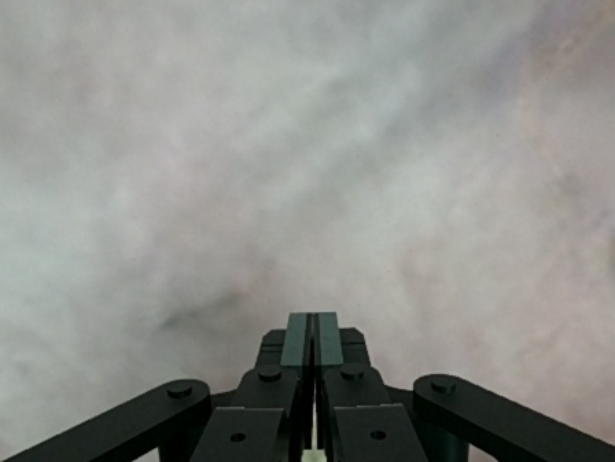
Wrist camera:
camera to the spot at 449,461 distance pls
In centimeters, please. Approx. 10.5 cm
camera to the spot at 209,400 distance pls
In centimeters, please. Approx. 10.9 cm
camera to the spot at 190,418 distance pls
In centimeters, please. Approx. 10.4 cm
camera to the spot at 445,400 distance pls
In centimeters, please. Approx. 10.3 cm
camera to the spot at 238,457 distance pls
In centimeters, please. Approx. 7.9 cm
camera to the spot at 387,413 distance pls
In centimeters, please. Approx. 9.0 cm
